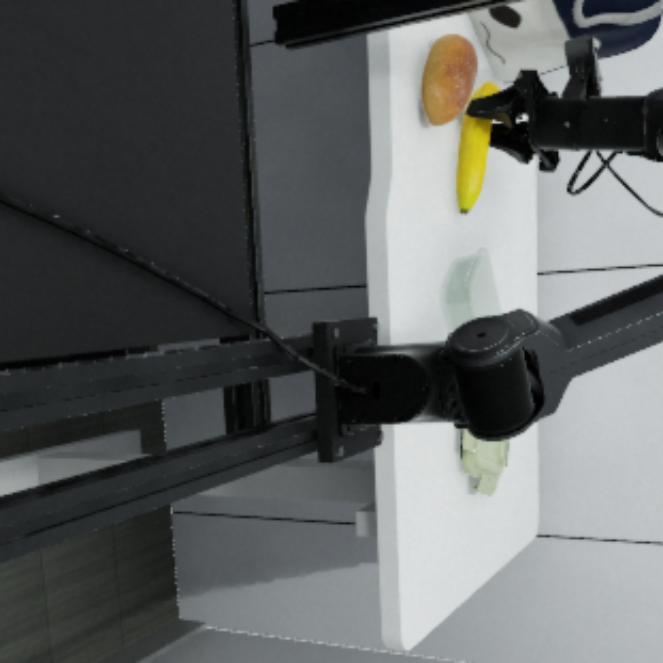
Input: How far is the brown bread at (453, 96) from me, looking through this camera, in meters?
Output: 1.10
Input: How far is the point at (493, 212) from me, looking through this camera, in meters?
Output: 1.38
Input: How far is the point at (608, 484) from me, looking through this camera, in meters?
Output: 1.57
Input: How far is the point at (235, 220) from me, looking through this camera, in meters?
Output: 0.79
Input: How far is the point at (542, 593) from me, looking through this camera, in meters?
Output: 1.62
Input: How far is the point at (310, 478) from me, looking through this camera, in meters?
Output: 1.33
